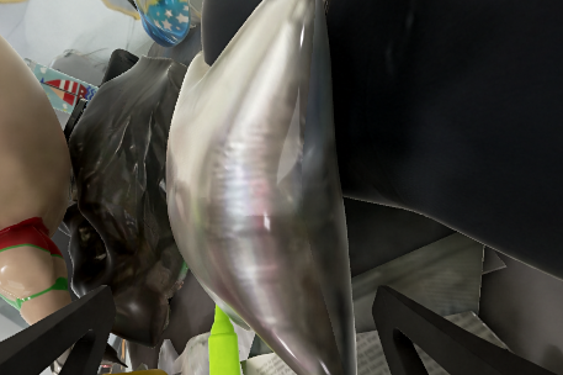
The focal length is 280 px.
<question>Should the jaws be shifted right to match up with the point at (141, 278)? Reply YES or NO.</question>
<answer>NO</answer>
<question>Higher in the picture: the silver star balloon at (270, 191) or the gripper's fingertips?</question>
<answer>the silver star balloon at (270, 191)</answer>
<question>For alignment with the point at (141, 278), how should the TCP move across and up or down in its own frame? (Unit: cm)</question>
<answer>left by 13.8 cm, down by 17.1 cm</answer>
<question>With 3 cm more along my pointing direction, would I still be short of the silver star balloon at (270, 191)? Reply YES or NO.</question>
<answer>NO</answer>
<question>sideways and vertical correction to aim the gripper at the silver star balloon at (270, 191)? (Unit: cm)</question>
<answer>right by 1.0 cm, up by 3.7 cm</answer>
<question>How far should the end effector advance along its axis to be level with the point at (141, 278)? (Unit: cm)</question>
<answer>20.5 cm</answer>
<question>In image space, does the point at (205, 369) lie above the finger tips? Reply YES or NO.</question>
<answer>NO</answer>
